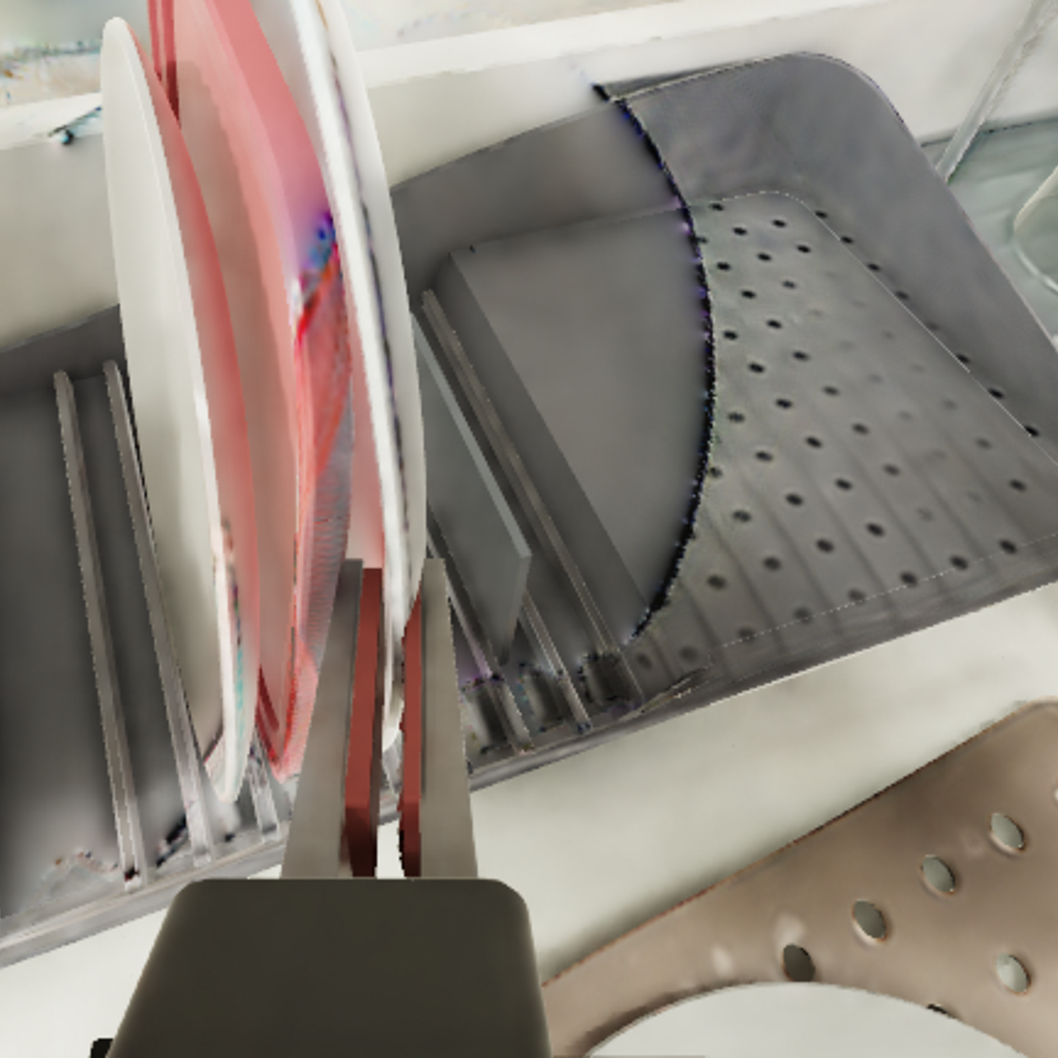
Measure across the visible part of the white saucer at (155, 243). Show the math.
Actual span ≈ 13.1 cm
Edge pixels: (136, 36), (242, 781)
Apparent span = √((242 - 136)² + (781 - 36)²) = 753 px
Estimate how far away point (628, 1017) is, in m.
0.216
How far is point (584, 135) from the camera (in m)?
0.331
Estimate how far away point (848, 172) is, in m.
0.350
